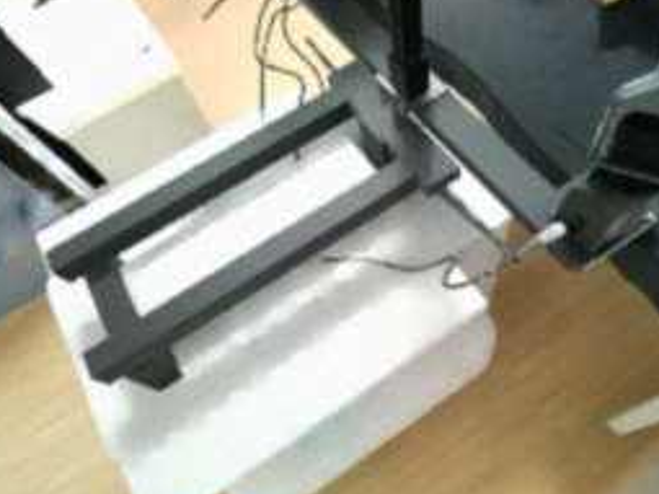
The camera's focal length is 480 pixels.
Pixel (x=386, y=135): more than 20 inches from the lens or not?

yep

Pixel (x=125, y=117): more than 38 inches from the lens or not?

yep

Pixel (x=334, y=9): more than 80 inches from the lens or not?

nope

